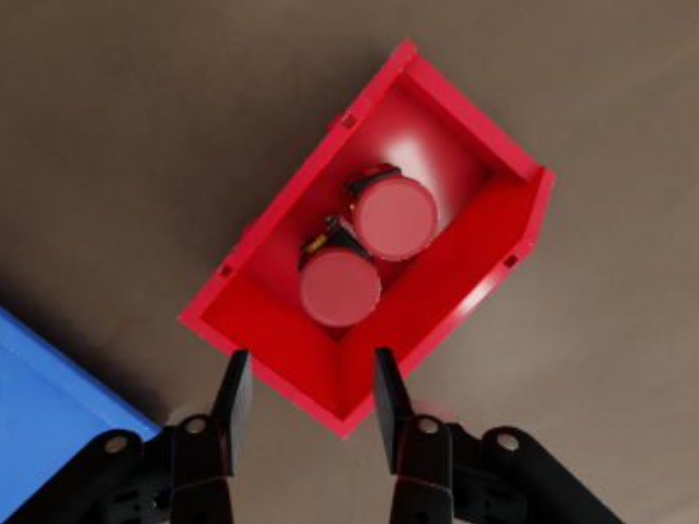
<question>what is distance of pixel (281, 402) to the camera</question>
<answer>30.6 cm</answer>
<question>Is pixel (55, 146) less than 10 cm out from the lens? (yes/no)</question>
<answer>no</answer>
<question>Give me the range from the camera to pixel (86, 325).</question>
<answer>27.1 cm</answer>
